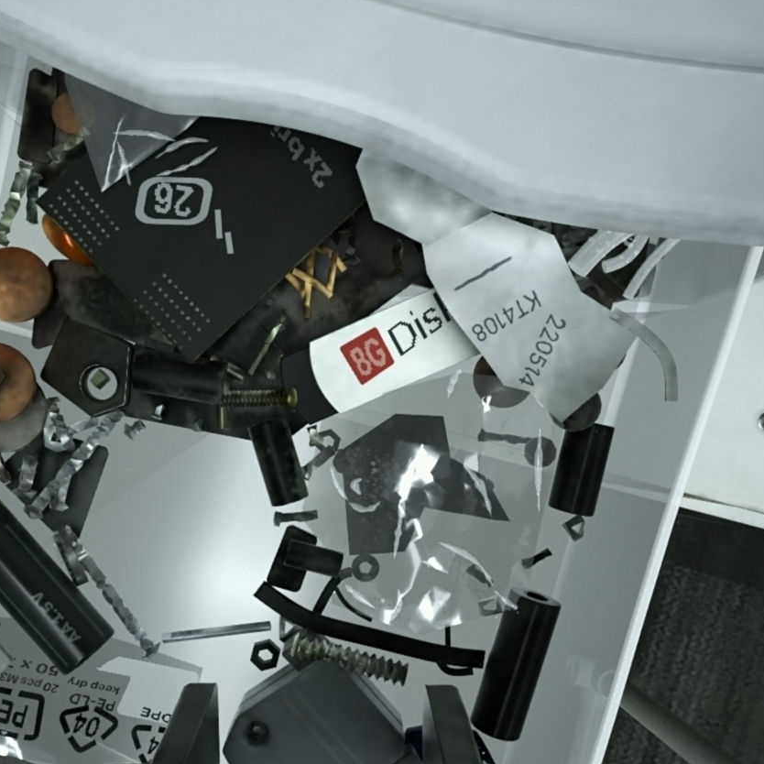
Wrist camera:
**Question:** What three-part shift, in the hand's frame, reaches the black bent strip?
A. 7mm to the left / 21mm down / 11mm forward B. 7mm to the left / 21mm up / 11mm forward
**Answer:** B

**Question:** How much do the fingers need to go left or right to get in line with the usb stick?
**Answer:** 6mm to the right

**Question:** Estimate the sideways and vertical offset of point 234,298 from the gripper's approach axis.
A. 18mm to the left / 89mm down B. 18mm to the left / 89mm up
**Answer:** B

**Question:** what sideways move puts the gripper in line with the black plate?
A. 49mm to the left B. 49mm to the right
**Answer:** A

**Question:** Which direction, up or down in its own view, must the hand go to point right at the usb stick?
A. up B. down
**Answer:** A

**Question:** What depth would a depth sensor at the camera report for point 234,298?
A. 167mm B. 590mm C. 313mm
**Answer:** A

